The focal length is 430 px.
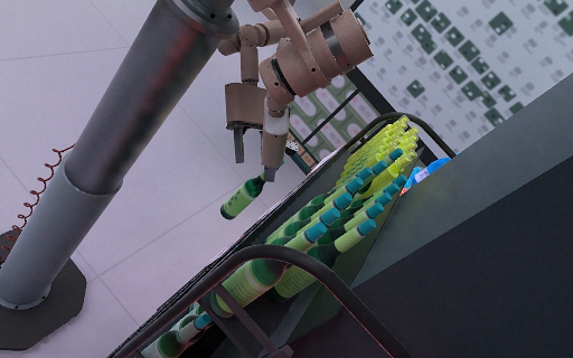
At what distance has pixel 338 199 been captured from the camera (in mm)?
655

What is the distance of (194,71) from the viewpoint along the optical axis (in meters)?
0.972

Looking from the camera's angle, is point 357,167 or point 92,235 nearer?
point 357,167

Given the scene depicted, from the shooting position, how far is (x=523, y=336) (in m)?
0.527

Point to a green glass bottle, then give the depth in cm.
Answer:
(237, 208), 112.0 cm

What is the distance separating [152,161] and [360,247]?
6.560 feet

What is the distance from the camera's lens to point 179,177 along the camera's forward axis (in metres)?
2.605

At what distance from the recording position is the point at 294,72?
54.2cm

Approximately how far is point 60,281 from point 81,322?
0.625 ft

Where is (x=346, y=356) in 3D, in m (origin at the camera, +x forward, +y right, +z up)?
(0.666, 0.092, -0.273)

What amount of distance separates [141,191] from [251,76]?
1.481 m

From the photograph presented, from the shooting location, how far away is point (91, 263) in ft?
6.390

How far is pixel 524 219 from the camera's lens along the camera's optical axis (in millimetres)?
482

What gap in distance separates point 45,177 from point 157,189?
573mm

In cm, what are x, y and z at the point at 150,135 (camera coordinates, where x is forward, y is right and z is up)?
(111.2, -35.0, 11.1)

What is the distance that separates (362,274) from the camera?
647mm

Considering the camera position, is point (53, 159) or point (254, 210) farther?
point (254, 210)
